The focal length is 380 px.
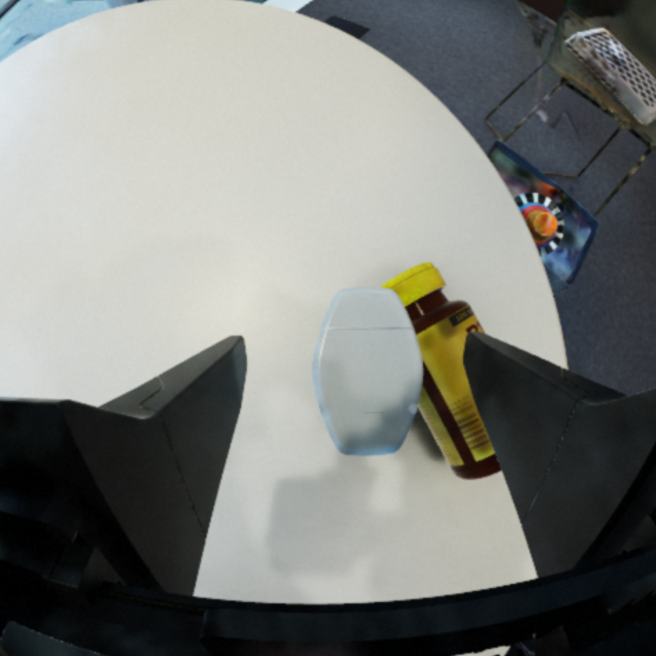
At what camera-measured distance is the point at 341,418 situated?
0.320 feet

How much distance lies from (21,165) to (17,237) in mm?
77

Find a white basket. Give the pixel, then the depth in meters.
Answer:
(628, 70), 0.616 meters

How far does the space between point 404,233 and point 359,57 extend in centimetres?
16.0

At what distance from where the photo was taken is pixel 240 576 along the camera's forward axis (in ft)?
0.653

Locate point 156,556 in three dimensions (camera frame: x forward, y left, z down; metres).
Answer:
(0.055, 0.031, 0.040)

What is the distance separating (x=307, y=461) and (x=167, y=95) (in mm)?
291

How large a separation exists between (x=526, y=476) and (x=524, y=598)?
57 mm

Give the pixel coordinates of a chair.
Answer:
(583, 6)

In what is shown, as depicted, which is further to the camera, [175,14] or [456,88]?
[456,88]

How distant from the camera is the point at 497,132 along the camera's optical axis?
1.413 meters

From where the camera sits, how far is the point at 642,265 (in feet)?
4.403

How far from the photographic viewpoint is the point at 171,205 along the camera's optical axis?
0.235 metres

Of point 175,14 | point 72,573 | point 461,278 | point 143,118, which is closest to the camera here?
point 72,573

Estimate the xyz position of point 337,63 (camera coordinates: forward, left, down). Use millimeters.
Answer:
(253, -8, -208)

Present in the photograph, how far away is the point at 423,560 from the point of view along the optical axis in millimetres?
200

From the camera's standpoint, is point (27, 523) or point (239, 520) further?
point (239, 520)

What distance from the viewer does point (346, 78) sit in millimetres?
250

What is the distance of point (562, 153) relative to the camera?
142.0 cm
